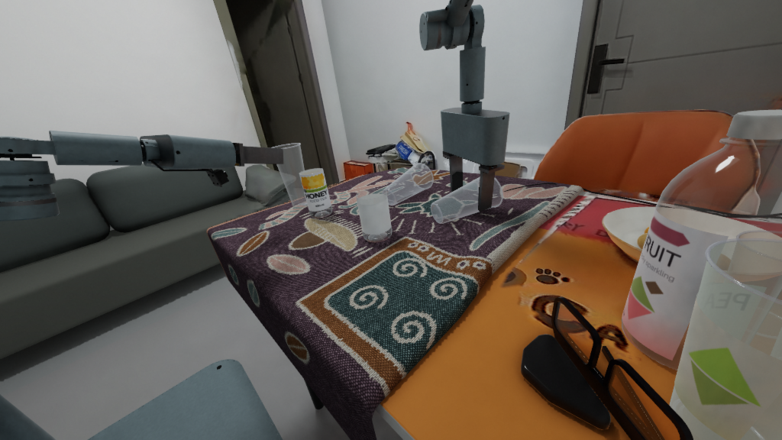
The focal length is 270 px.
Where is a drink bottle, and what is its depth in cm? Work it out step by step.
Pixel: (321, 207)
Edges: (310, 168), (322, 217)
Size in pixels = sqrt((322 - 310)**2 + (217 - 168)**2) = 50 px
True size ~ 12.8 cm
Distance from the camera = focal length * true size / size in pixels = 270 * 12.8 / 50 = 69.1 cm
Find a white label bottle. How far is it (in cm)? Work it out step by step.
Pixel: (374, 231)
Edges: (370, 188), (378, 242)
Size in pixels = sqrt((378 - 370)**2 + (242 - 188)**2) = 55 px
True size ~ 10.9 cm
Distance from the camera = focal length * true size / size in pixels = 270 * 10.9 / 55 = 53.5 cm
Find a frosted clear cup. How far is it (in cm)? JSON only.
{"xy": [451, 207], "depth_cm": 54.6}
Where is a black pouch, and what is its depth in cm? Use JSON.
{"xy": [572, 394], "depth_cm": 23.5}
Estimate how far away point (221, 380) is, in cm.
67.9
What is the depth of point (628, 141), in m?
0.786
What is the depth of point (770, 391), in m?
0.155
